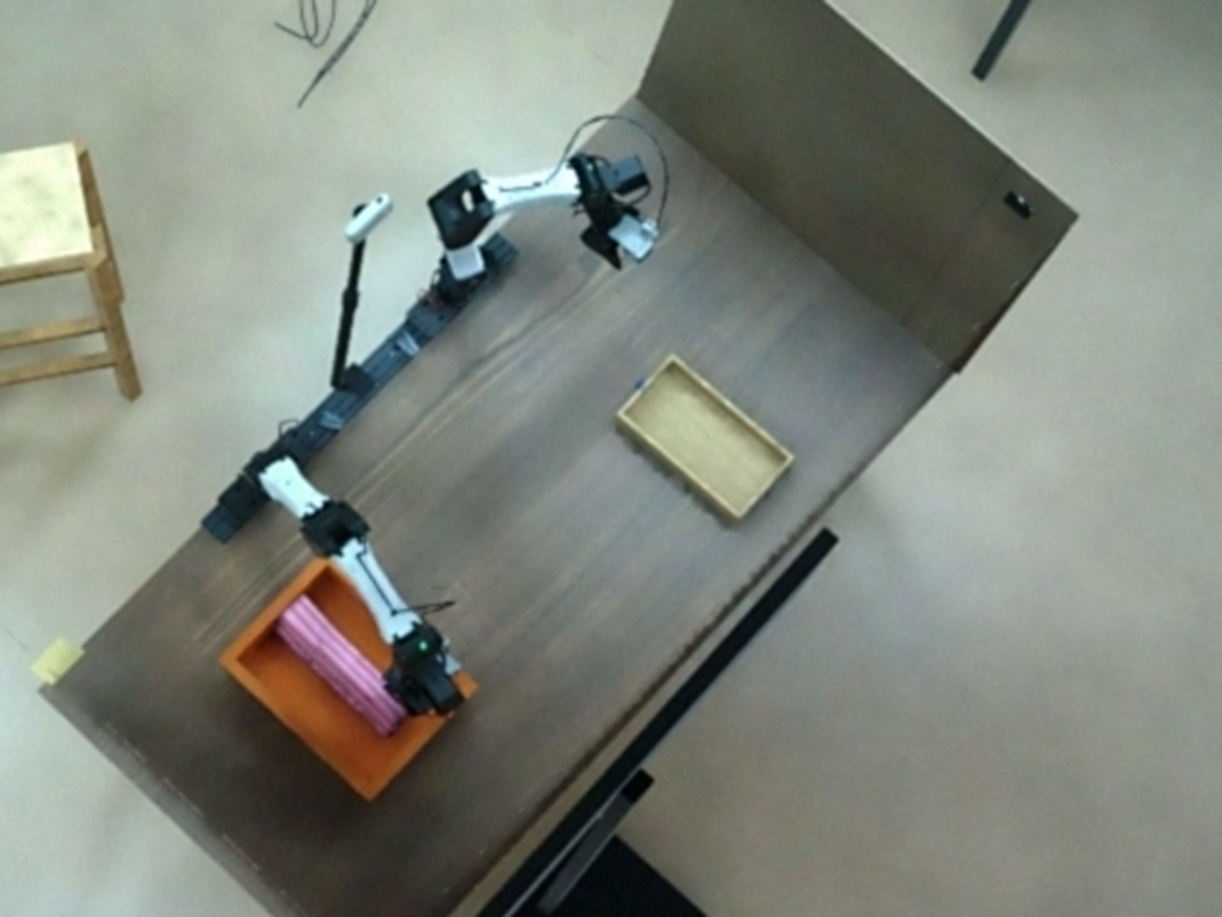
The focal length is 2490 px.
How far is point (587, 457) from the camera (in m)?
4.629
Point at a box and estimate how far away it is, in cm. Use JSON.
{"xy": [677, 399], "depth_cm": 465.8}
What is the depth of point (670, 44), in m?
4.509
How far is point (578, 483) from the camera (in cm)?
461.7
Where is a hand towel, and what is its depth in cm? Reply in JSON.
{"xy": [384, 714], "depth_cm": 443.2}
